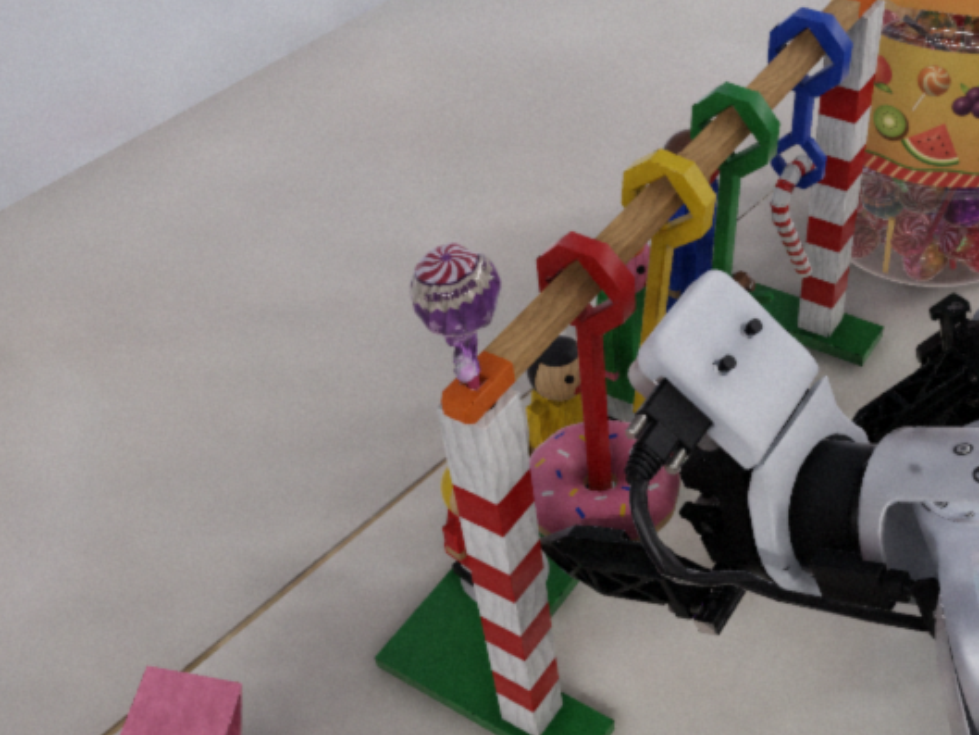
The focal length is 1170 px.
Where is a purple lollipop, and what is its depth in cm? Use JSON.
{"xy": [465, 280], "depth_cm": 33.3}
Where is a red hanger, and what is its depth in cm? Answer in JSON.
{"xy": [569, 252], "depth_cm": 40.5}
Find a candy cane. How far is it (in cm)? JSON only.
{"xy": [789, 239], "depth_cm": 58.7}
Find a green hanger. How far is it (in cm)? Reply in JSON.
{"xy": [746, 165], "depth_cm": 48.3}
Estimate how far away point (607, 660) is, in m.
0.551
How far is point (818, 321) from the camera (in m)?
0.679
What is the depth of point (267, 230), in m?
0.797
